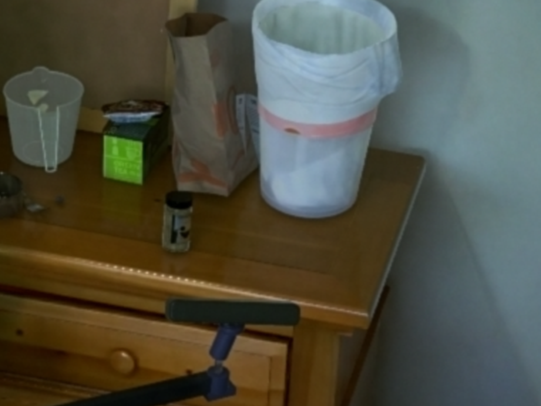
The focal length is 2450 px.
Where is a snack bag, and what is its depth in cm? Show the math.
Pixel: (128, 107)
Endpoints: (102, 111), (162, 111)
Size in the image = 162 − 102 = 60 px
True size ≈ 10.5 cm
Depth = focal length × true size ÷ size in the image = 2450 × 10.5 ÷ 60 = 428.8 cm
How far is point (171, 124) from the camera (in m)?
4.189
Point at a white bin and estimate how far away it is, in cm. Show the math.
Pixel: (321, 44)
Endpoints: (257, 105), (381, 98)
Size in the image = √((381 − 257)² + (105 − 98)²) = 124 px
True size ≈ 20.6 cm
Depth = focal length × true size ÷ size in the image = 2450 × 20.6 ÷ 124 = 407.0 cm
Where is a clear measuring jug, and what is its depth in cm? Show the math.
Pixel: (40, 143)
Endpoints: (29, 163), (47, 68)
Size in the image = √((47 − 29)² + (163 − 68)²) = 97 px
True size ≈ 17.0 cm
Depth = focal length × true size ÷ size in the image = 2450 × 17.0 ÷ 97 = 429.4 cm
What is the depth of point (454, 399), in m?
4.560
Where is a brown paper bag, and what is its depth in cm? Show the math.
Pixel: (209, 90)
Endpoints: (207, 13), (217, 193)
Size in the image = √((217 − 207)² + (193 − 13)²) = 180 px
True size ≈ 29.9 cm
Depth = focal length × true size ÷ size in the image = 2450 × 29.9 ÷ 180 = 407.0 cm
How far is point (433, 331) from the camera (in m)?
4.487
